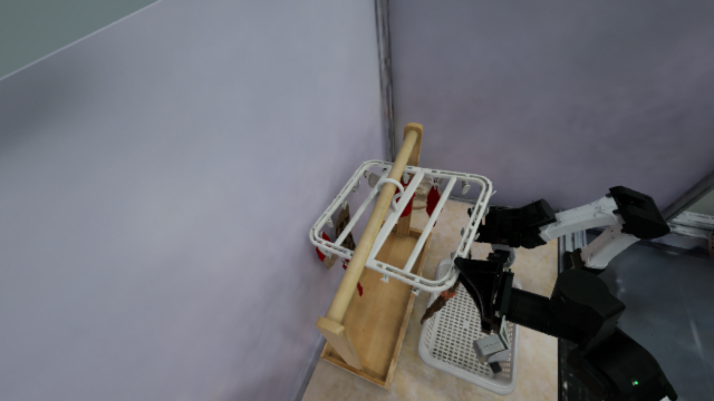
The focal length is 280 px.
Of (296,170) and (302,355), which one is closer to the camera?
(296,170)

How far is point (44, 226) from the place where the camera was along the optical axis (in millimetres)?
260

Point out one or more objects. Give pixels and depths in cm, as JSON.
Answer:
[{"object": "wooden stand", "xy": [368, 330], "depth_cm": 96.6}, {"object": "white plastic basket", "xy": [494, 384], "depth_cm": 74.5}, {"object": "white clip hanger", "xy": [348, 187], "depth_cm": 80.4}]

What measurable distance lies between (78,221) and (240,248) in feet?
0.821

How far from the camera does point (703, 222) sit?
1.048 meters

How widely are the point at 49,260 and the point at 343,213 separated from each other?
630 mm

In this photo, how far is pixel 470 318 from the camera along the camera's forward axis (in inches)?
37.32

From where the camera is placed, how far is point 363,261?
52.1 centimetres

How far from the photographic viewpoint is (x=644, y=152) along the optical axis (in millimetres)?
865

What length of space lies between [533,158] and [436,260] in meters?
0.524

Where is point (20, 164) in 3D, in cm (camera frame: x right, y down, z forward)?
(-28.8, -3.1, 23.7)

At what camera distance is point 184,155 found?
1.222 ft

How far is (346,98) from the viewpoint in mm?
776

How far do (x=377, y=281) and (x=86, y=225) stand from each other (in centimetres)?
90.7

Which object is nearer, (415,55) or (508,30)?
(508,30)

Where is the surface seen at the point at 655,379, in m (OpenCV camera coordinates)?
(0.379, 0.227, 0.352)

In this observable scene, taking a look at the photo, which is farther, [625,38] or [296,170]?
[625,38]

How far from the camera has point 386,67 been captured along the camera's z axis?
94.0 centimetres
